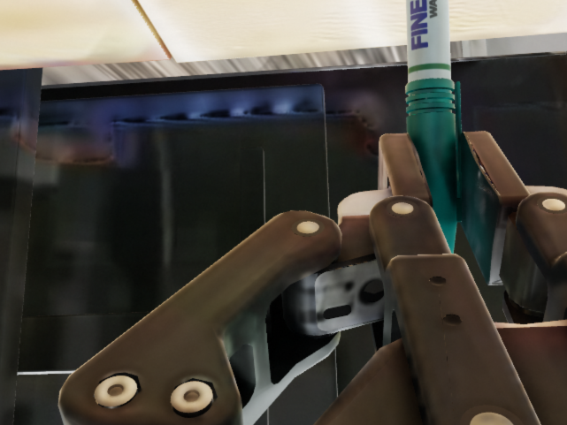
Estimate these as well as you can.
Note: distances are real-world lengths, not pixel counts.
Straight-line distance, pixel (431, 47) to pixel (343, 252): 6.6cm.
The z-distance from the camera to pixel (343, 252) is 12.1cm.
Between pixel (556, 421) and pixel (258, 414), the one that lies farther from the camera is pixel (258, 414).
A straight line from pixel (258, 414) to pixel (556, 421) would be 5.1cm long.
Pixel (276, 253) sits 11.0cm from the camera.
